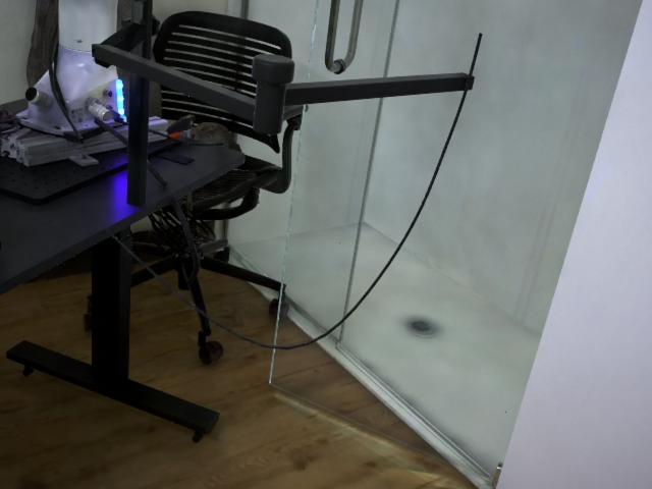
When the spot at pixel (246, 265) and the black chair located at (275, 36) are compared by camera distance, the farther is the spot at pixel (246, 265).
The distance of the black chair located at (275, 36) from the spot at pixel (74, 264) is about 3 ft.
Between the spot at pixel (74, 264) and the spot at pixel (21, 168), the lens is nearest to the spot at pixel (21, 168).
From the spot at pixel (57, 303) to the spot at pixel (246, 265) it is 2 ft.
